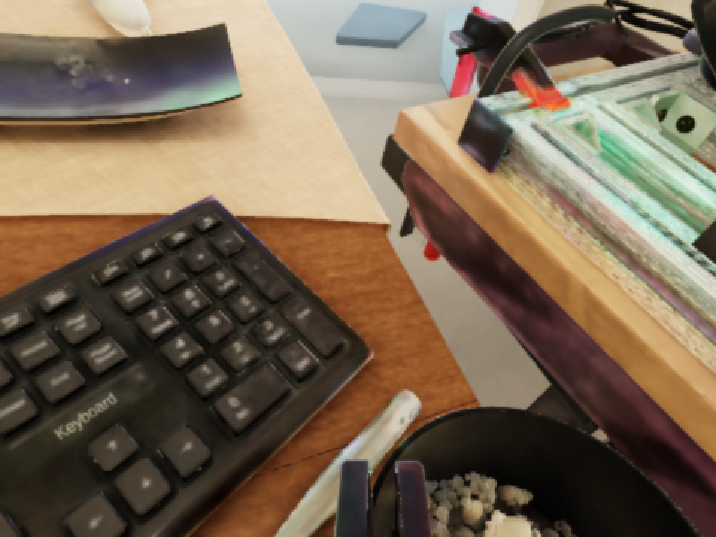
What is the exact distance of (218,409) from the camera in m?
0.222

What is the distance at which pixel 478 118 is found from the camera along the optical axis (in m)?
0.336

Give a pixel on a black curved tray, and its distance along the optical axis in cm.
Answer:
(140,75), 36.4 cm

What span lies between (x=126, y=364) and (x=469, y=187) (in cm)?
24.2

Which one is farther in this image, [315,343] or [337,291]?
[337,291]

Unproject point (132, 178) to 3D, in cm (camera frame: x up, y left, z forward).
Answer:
(5.9, 14.7, 32.6)

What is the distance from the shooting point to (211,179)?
1.111 feet

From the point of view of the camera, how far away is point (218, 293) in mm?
256

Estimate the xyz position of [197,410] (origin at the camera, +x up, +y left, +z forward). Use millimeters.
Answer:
(-64, 72, 223)

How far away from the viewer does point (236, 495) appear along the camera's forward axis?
0.217 m

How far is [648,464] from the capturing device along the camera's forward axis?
12.10 inches

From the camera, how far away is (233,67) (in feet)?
1.196

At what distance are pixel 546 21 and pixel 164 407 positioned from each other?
1.088 ft

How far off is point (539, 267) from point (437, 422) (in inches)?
8.54

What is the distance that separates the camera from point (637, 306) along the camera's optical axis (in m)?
0.287

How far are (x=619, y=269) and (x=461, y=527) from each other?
206 millimetres

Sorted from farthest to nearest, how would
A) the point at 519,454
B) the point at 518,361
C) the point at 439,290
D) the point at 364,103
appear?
1. the point at 364,103
2. the point at 439,290
3. the point at 518,361
4. the point at 519,454

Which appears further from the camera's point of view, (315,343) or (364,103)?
(364,103)
